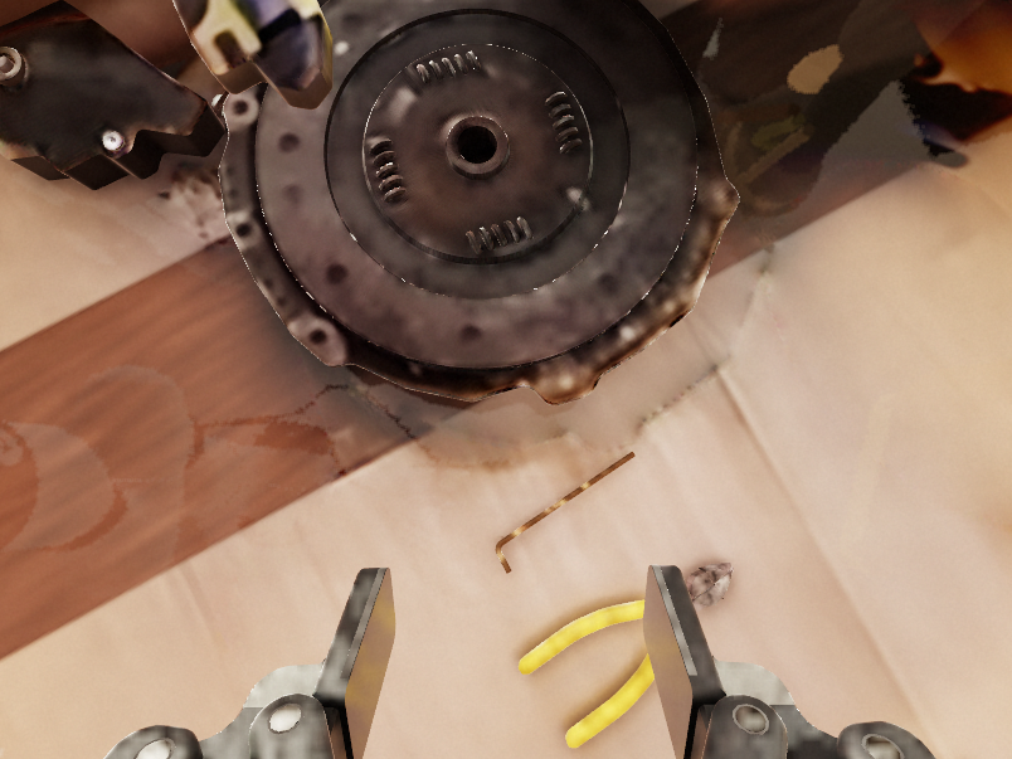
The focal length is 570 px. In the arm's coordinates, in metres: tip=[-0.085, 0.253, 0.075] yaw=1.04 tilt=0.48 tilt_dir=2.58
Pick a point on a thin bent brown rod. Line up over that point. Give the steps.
Thin bent brown rod: at (587, 486)
Spot straight below the gripper: (514, 515)
Offset right in the picture ≈ 0.038 m
Offset up in the picture ≈ 0.016 m
Picture right, in the arm's axes = (cos(yaw), sin(yaw)) = (cos(1.04), sin(1.04)) = (0.506, 0.862)
Picture up, in the arm's axes = (-sin(yaw), cos(yaw)) = (-0.862, 0.506)
Move = offset right * picture right + offset up * picture up = 0.038 * (0.506, 0.862) + 0.016 * (-0.862, 0.506) = (0.005, 0.041) m
Goal = tip + move = (-0.085, 0.253) + (0.005, 0.041) = (-0.080, 0.294) m
Length of the move = sqrt(0.005^2 + 0.041^2) = 0.041 m
Lined up to begin with (within 0.02 m)? 0.041 >= 0.02, so no
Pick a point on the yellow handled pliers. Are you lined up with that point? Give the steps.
Yellow handled pliers: at (629, 614)
Spot straight below the gripper: (514, 515)
Offset right in the picture ≈ 0.059 m
Offset up in the picture ≈ -0.049 m
Picture right, in the arm's axes = (cos(yaw), sin(yaw)) = (cos(1.04), sin(1.04)) = (0.506, 0.862)
Picture up, in the arm's axes = (-sin(yaw), cos(yaw)) = (-0.862, 0.506)
Move = offset right * picture right + offset up * picture up = 0.059 * (0.506, 0.862) + (-0.049) * (-0.862, 0.506) = (0.072, 0.026) m
Goal = tip + move = (-0.085, 0.253) + (0.072, 0.026) = (-0.013, 0.279) m
Length of the move = sqrt(0.072^2 + 0.026^2) = 0.077 m
Lined up (within 0.02 m)? 0.077 >= 0.02, so no
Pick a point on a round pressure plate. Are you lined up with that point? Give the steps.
Round pressure plate: at (708, 208)
Spot straight below the gripper: (514, 515)
Offset right in the picture ≈ 0.095 m
Offset up in the picture ≈ 0.156 m
Picture right, in the arm's axes = (cos(yaw), sin(yaw)) = (cos(1.04), sin(1.04)) = (0.506, 0.862)
Picture up, in the arm's axes = (-sin(yaw), cos(yaw)) = (-0.862, 0.506)
Move = offset right * picture right + offset up * picture up = 0.095 * (0.506, 0.862) + 0.156 * (-0.862, 0.506) = (-0.086, 0.161) m
Goal = tip + move = (-0.085, 0.253) + (-0.086, 0.161) = (-0.171, 0.414) m
Length of the move = sqrt((-0.086)^2 + 0.161^2) = 0.183 m
Lined up (within 0.02 m)? 0.183 >= 0.02, so no
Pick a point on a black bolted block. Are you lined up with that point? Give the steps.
Black bolted block: at (97, 95)
Spot straight below the gripper: (514, 515)
Offset right in the picture ≈ -0.216 m
Offset up in the picture ≈ 0.216 m
Picture right, in the arm's axes = (cos(yaw), sin(yaw)) = (cos(1.04), sin(1.04)) = (0.506, 0.862)
Picture up, in the arm's axes = (-sin(yaw), cos(yaw)) = (-0.862, 0.506)
Move = offset right * picture right + offset up * picture up = -0.216 * (0.506, 0.862) + 0.216 * (-0.862, 0.506) = (-0.295, -0.077) m
Goal = tip + move = (-0.085, 0.253) + (-0.295, -0.077) = (-0.380, 0.176) m
Length of the move = sqrt((-0.295)^2 + (-0.077)^2) = 0.305 m
Lined up (within 0.02 m)? 0.305 >= 0.02, so no
